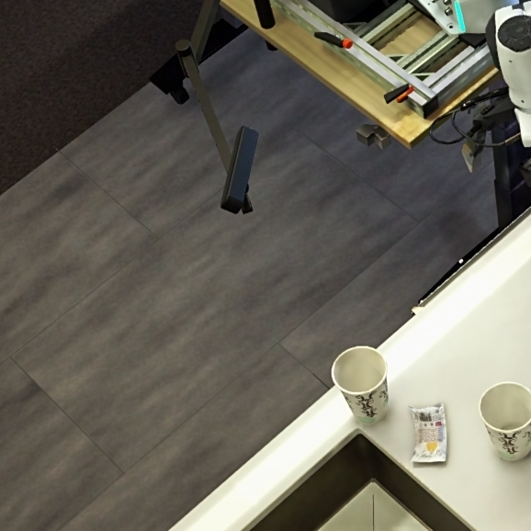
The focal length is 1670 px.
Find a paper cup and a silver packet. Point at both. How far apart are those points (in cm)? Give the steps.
Paper cup: pixel (500, 407), depth ≈ 261.9 cm
Silver packet: pixel (435, 419), depth ≈ 268.1 cm
Offset across the image ≈ 10.1 cm
Depth offset = 268.1 − 261.9 = 6.2 cm
Straight-line distance = √(offset across the image² + depth offset²) = √(10.1² + 6.2²) = 11.9 cm
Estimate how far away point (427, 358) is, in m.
2.766
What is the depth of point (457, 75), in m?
3.248
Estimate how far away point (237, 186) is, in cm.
262.6
